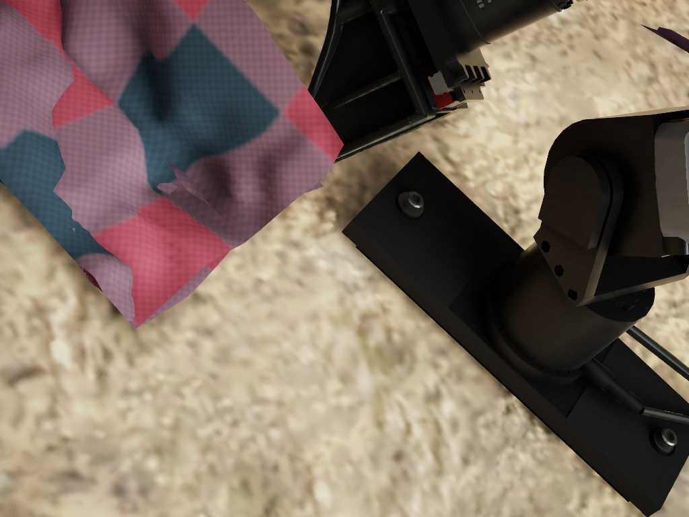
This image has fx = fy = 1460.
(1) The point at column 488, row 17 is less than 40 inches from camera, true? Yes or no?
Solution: Yes.
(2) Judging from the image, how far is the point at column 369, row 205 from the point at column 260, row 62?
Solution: 4.5 inches.
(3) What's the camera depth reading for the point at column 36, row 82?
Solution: 25.9 inches.
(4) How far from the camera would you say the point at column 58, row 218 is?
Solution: 25.1 inches.
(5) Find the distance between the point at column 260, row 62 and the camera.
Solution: 25.5 inches.
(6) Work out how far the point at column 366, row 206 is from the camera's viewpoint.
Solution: 28.7 inches.
